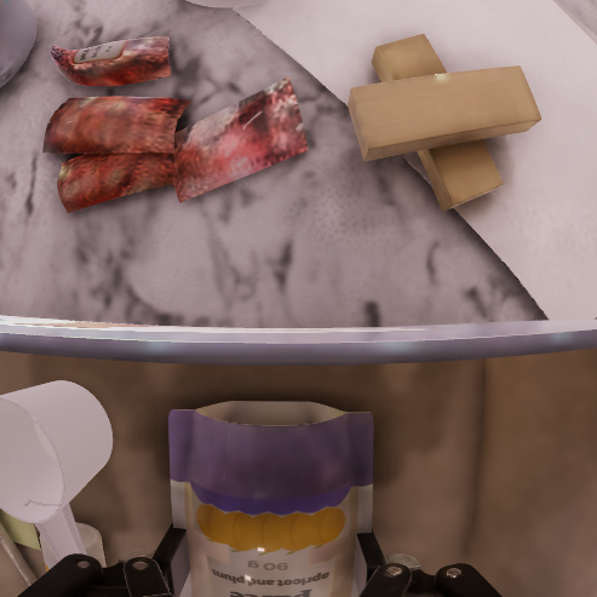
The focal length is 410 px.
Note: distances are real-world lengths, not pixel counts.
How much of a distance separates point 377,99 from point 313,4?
79mm

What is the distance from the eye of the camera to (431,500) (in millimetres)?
162

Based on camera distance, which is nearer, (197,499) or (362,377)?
(197,499)

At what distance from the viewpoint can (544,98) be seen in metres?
0.161

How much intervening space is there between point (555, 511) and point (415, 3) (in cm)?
22.4

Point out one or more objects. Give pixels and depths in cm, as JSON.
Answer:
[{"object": "small white cup", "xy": [61, 451], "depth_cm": 11.6}, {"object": "wooden block", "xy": [463, 172], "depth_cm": 15.0}, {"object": "sachet", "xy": [252, 135], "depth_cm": 15.9}]

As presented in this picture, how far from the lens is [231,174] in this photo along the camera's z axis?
0.163 meters

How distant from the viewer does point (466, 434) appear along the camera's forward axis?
163 millimetres

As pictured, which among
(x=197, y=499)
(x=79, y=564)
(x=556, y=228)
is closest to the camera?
(x=79, y=564)

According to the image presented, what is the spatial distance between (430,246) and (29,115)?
0.205 m

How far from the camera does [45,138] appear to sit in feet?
0.529

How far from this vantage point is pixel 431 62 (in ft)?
0.489

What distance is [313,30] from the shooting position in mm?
164

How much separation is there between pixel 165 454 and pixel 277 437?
65 mm

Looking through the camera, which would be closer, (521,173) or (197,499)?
(197,499)

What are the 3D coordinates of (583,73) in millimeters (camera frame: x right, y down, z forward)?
(156, -115, 162)

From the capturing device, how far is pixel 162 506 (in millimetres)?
161

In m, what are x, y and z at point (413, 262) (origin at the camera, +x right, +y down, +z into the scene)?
(0.048, -0.014, 0.167)
